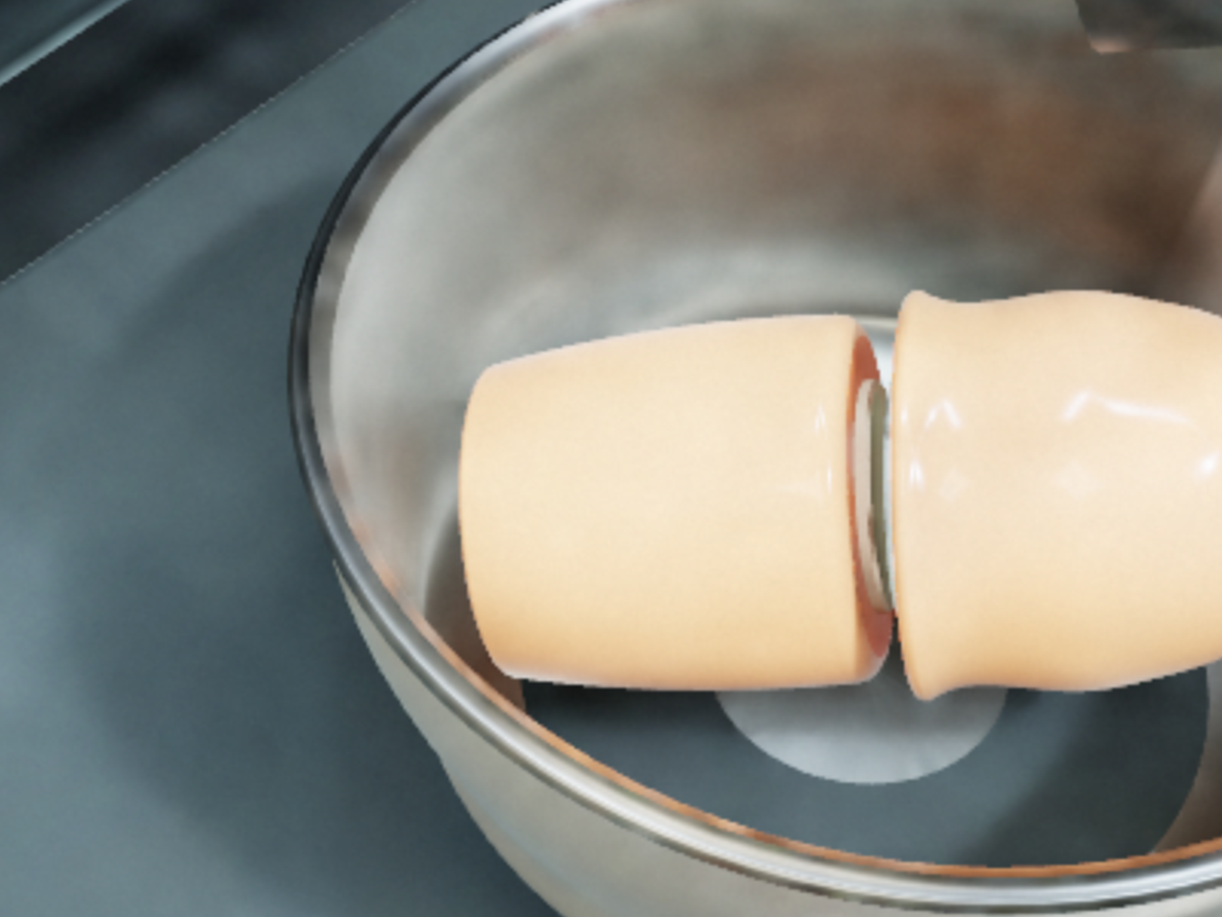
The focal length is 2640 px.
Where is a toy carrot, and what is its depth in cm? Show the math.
Position in the image: (1031, 508)
Opposite edges: (1197, 309), (1220, 656)
Span in pixels = sqrt((1220 - 1197)^2 + (656 - 309)^2) = 348 px
True span ≈ 3.2 cm
Depth = focal length * true span / span in pixels = 2640 * 3.2 / 348 = 24.3 cm
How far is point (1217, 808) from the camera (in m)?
0.271
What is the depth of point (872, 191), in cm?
29.7
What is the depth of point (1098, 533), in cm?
23.5
